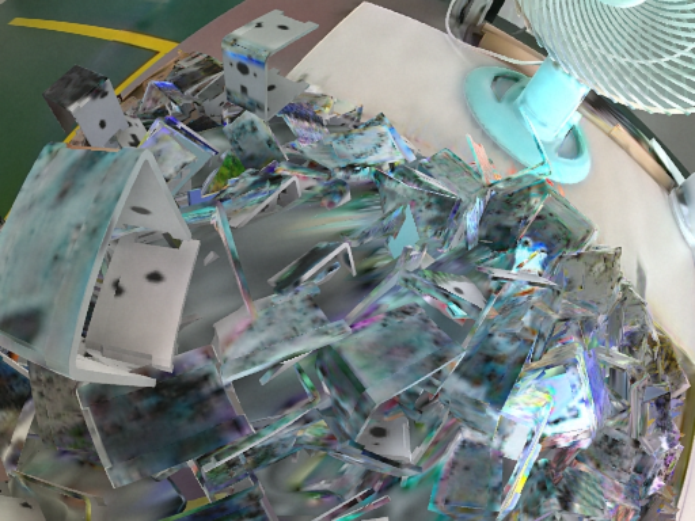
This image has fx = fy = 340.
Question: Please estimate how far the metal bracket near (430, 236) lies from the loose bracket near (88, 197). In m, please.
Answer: 0.138

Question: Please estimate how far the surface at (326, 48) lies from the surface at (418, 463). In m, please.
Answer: 0.364

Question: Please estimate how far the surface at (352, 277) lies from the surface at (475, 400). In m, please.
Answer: 0.056

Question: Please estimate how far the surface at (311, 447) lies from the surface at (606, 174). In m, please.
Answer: 0.454

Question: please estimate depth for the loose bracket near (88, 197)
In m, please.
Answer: 0.036

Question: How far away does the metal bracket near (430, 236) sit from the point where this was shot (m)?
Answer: 0.152

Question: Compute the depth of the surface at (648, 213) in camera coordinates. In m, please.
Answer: 0.331

